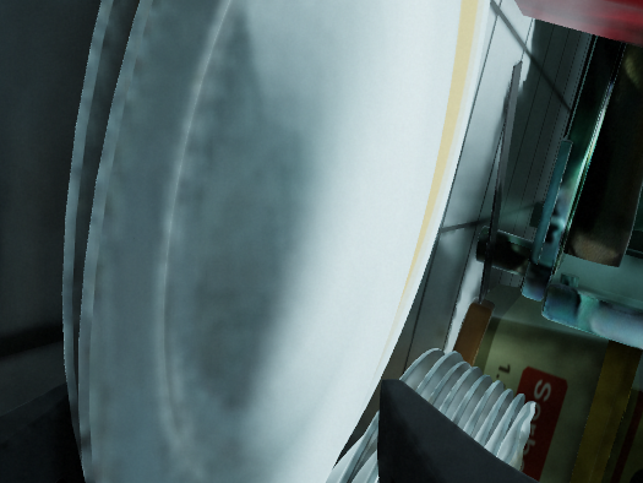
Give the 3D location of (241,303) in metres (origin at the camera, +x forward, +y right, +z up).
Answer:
(0.144, -0.016, -0.012)

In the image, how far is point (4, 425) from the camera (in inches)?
3.19

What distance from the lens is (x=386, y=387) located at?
0.100 m

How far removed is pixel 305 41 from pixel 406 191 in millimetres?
95

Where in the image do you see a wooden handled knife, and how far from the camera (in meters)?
(478,316), 0.444 meters

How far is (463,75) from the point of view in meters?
0.248

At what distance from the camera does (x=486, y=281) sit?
451 millimetres

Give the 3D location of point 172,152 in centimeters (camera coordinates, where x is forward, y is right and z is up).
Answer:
(9.1, -1.9, 1.1)

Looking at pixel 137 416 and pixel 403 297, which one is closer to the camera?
pixel 137 416

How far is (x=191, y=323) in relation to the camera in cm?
12.5

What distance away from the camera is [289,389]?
0.186 meters

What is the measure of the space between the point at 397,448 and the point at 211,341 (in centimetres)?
5.6

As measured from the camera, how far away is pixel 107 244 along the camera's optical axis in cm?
7.8

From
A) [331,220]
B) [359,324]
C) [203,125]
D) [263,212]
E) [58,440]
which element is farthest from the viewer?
[359,324]

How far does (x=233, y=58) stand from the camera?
0.381ft

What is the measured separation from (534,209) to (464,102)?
0.566 m

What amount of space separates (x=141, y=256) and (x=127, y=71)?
2.4 cm

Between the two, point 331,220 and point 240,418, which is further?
point 331,220
